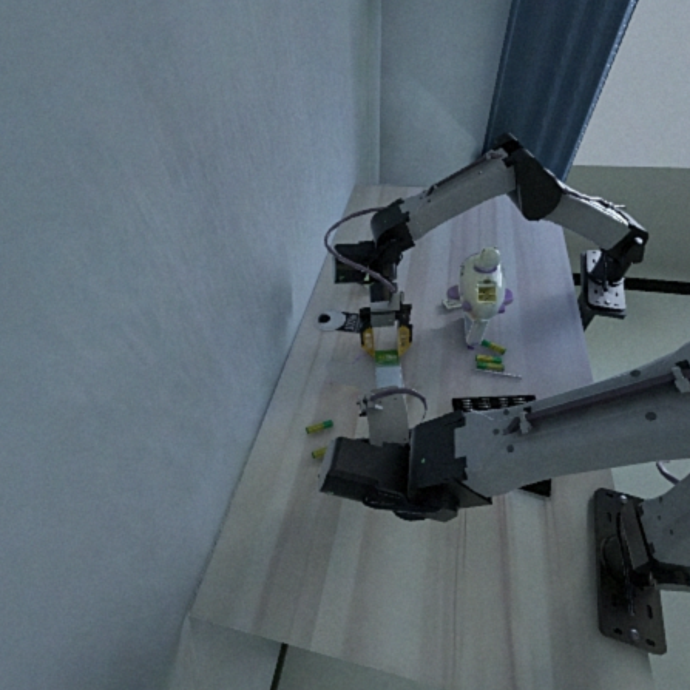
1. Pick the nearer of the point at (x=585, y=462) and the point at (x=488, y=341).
the point at (x=585, y=462)
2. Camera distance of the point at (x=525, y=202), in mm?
647 millimetres
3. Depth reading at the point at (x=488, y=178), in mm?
631 millimetres
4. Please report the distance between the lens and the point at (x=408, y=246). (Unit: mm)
690 millimetres
